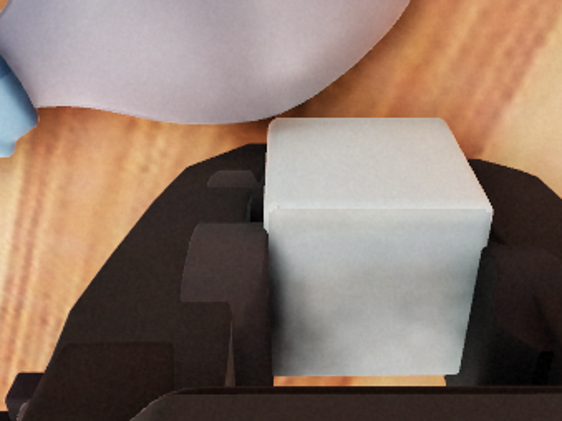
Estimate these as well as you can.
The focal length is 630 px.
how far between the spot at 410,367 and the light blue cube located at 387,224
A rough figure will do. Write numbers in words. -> two centimetres
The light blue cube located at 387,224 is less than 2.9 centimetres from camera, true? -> no
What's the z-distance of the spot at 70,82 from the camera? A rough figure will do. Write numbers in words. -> seven centimetres
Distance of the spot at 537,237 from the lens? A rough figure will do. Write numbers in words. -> seven centimetres
